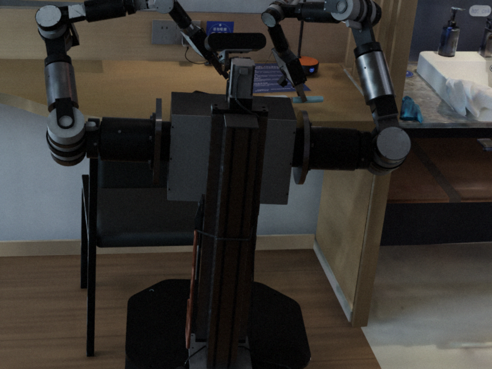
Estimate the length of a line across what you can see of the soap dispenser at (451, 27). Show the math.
Real size ≈ 18.0 cm
Endpoints: (445, 56), (456, 6)
Size in the image = sqrt((456 - 445)^2 + (56 - 6)^2) = 51 px
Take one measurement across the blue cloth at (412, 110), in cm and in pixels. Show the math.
Real size ≈ 6.5 cm
Endpoints: (410, 121), (414, 101)
Size in the image = sqrt((414 - 410)^2 + (121 - 101)^2) = 20 px
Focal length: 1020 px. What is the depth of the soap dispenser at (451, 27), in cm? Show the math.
Depth = focal length * real size / size in the image = 1020 * 18.0 / 51 = 360.0 cm
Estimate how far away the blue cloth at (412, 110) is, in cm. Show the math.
Depth = focal length * real size / size in the image = 1020 * 6.5 / 20 = 331.5 cm
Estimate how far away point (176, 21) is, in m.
2.980
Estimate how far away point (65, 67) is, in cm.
287.1
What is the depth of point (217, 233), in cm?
258.2
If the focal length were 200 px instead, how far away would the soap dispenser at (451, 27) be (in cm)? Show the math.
Depth = focal length * real size / size in the image = 200 * 18.0 / 51 = 70.6 cm
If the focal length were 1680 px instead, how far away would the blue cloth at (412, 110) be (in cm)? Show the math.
Depth = focal length * real size / size in the image = 1680 * 6.5 / 20 = 546.0 cm
